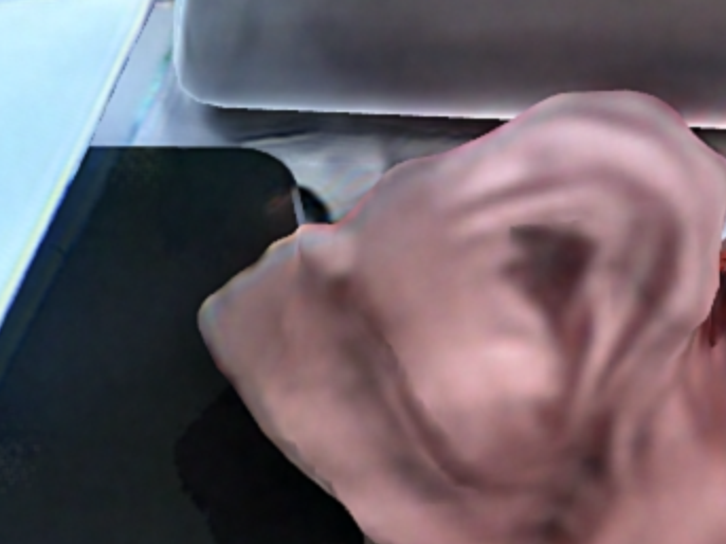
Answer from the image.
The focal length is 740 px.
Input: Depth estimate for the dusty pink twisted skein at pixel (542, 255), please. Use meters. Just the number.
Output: 0.105
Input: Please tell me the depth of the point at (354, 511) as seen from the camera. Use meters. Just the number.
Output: 0.095
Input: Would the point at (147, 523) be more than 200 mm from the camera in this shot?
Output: Nope
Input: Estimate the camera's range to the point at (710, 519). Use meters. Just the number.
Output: 0.096
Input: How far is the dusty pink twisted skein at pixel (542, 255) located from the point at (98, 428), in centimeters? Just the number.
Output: 6.6
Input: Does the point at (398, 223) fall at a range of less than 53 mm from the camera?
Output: Nope
